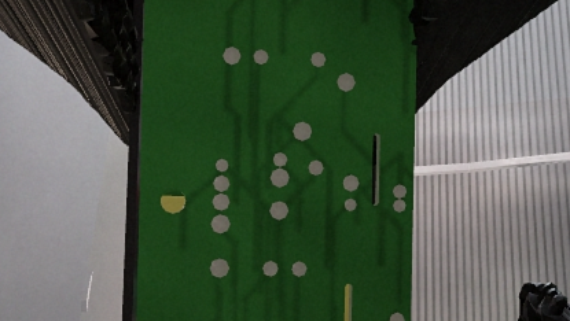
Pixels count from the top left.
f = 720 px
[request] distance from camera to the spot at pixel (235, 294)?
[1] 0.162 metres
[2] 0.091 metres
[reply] [2]
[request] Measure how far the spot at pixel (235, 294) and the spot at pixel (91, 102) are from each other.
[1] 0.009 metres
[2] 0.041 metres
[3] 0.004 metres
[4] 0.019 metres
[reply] [2]
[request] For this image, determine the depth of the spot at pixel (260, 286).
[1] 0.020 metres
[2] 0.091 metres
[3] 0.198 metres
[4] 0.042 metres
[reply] [2]
